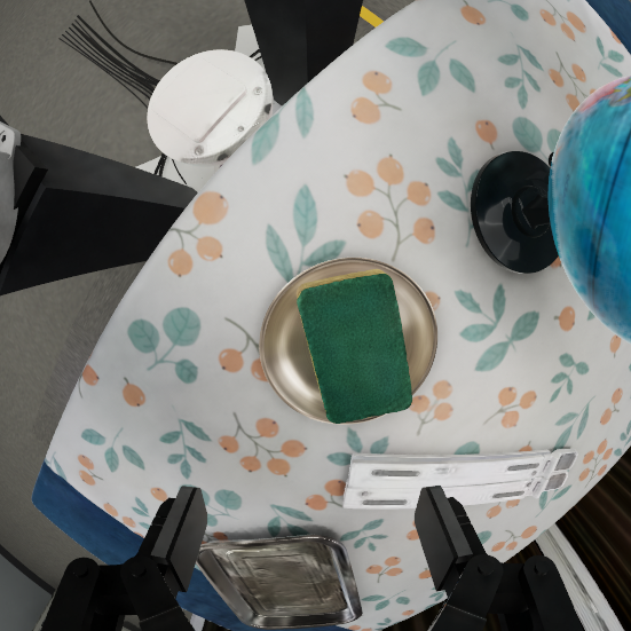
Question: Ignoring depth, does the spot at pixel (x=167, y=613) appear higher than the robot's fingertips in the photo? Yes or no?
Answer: No.

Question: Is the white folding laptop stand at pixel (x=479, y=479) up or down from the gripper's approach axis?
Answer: For pointing at the white folding laptop stand at pixel (x=479, y=479), the required vertical shift in the gripper's own frame is down.

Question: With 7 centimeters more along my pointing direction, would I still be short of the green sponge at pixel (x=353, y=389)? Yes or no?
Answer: yes

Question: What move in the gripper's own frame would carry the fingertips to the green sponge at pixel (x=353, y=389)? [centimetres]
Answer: The fingertips will meet the green sponge at pixel (x=353, y=389) after a gripper-frame move of 3.2 centimeters right, 1.0 centimeters down and 11.9 centimeters forward.

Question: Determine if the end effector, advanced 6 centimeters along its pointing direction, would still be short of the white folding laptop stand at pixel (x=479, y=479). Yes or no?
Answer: yes

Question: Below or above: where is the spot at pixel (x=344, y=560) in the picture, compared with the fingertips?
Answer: The spot at pixel (x=344, y=560) appears below the fingertips in the picture.

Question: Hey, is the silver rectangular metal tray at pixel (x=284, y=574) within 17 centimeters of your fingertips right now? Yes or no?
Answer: no

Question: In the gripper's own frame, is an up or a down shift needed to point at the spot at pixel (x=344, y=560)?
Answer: In gripper coordinates, pointing straight at the spot at pixel (x=344, y=560) requires the gripper to move down.

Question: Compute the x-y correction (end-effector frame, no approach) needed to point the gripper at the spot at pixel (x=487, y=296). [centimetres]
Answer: 14.9 centimeters right and 5.5 centimeters up should do it.

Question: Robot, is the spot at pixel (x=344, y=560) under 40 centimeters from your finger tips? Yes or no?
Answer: yes

